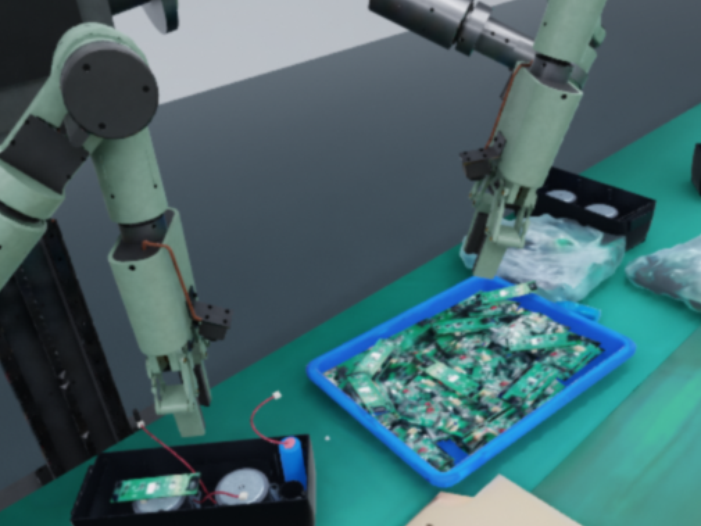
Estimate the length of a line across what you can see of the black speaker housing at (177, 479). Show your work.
Real span ≈ 23.0 cm
Edges: (80, 488), (314, 467)
Span in pixels = √((314 − 80)² + (488 − 467)²) = 235 px
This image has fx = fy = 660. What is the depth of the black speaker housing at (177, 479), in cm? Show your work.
Distance from the camera = focal length × real span ÷ span in pixels = 660 × 23.0 ÷ 235 = 64.6 cm
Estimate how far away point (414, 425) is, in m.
0.748
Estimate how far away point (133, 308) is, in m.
0.528
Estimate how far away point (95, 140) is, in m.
0.457
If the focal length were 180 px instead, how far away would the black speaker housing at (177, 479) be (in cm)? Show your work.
Distance from the camera = focal length × real span ÷ span in pixels = 180 × 23.0 ÷ 235 = 17.6 cm
